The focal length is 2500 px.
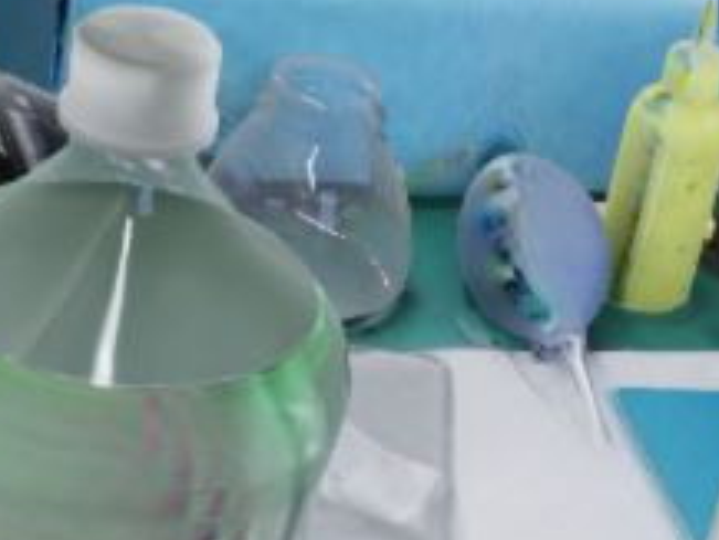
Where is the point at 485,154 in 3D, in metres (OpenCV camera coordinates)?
(0.045, -0.042, 0.902)

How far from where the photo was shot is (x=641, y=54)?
900mm

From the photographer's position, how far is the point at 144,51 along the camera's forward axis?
0.500m

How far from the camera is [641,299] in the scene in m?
0.864

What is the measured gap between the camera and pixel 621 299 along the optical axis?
866 mm

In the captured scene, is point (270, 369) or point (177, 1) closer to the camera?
point (270, 369)

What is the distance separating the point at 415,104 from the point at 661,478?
0.592ft

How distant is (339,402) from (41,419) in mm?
70

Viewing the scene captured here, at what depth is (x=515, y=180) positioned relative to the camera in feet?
2.772

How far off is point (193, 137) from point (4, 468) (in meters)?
0.077

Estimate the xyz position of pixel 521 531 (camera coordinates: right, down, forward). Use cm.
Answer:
(4.8, 7.7, 74.0)

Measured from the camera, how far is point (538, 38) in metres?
0.884

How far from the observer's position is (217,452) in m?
0.503

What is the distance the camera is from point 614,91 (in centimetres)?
90.4

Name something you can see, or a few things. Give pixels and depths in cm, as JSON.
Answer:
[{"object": "large green bottle", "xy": [48, 329], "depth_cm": 50.2}]

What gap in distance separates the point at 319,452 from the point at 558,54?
392 mm

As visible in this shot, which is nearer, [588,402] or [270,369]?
[270,369]
